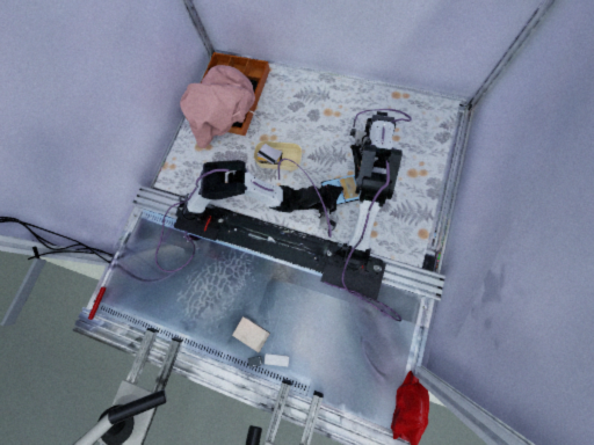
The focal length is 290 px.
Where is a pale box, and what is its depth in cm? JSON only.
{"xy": [244, 330], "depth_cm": 99.6}
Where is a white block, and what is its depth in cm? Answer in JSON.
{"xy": [273, 359], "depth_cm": 97.4}
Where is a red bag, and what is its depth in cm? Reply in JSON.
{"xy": [418, 407], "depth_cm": 84.0}
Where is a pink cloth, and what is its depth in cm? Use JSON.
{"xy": [209, 97], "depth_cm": 103.2}
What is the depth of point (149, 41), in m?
1.05
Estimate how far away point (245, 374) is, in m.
0.98
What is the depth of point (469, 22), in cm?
90.9
